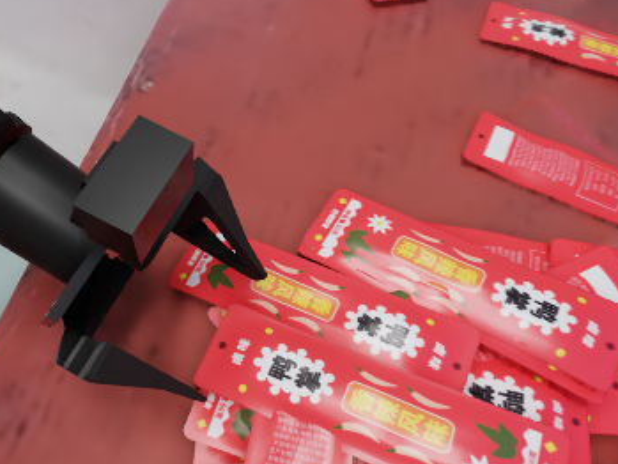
nearer item, the point at column 362, row 259 vs the point at column 473, row 146	the point at column 362, row 259
nearer item, the point at column 498, row 369 vs the point at column 293, row 440	the point at column 293, row 440
nearer item, the point at column 117, row 225 vs the point at column 496, row 316	the point at column 117, row 225
the point at column 491, row 383 observed depth	11.6 inches
